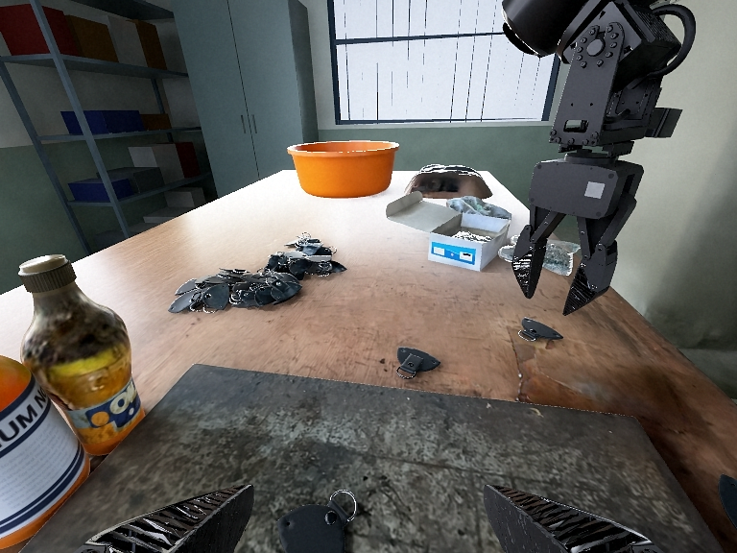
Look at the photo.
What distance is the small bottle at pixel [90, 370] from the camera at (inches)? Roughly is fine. About 9 inches
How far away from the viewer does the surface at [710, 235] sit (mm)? About 1281 millimetres
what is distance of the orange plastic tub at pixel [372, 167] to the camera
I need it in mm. About 1008 millimetres
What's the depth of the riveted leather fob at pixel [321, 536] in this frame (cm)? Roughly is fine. About 20 centimetres
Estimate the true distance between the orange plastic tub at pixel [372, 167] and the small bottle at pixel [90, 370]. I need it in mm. About 906 millimetres
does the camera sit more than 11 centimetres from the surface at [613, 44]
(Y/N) Y
